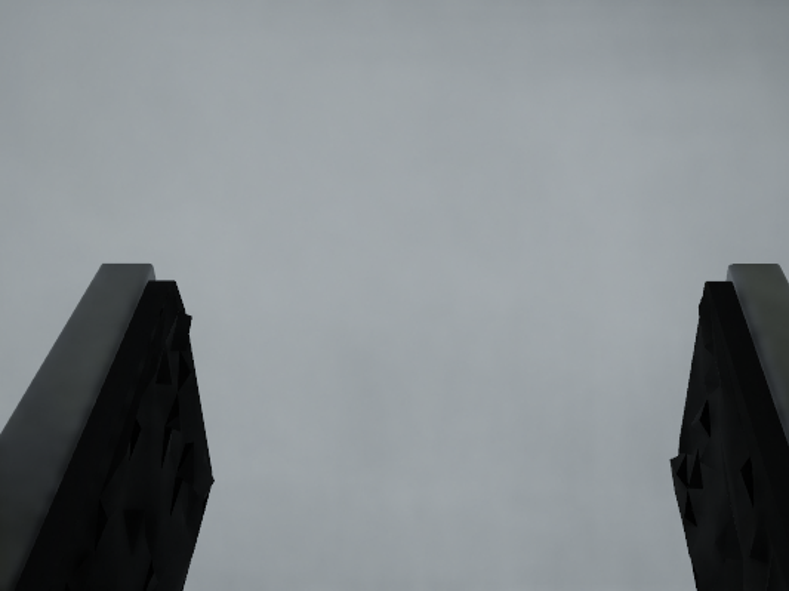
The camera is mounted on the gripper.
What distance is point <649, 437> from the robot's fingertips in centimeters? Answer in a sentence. The fingertips are 11.0 cm from point <649, 437>.
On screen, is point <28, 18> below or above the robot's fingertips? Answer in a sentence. Point <28, 18> appears above the robot's fingertips in the photo.
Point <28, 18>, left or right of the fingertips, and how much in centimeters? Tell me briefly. Approximately 6.6 cm left.
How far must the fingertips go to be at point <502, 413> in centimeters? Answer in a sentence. The gap is 10.1 cm.
